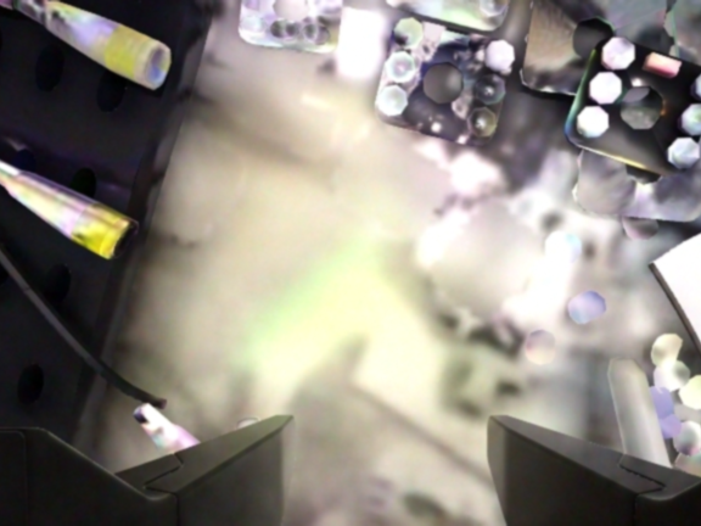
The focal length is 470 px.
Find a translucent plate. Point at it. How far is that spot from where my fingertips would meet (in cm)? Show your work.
Where the fingertips would meet: pixel (391, 441), depth ≈ 10.4 cm
Translucent plate: pixel (262, 22), depth ≈ 16.4 cm
Ahead = object depth − fingertip depth = 16.4 − 10.4 = 6.0 cm
Right of the fingertips ≈ -4.3 cm
Down from the fingertips ≈ -12.4 cm
Total distance = √(ahead² + right² + down²) = √(6.0² + (-4.3)² + (-12.4)²) = 14.4 cm
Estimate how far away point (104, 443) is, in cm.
19.0
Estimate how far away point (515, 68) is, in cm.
17.1
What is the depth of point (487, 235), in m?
0.18
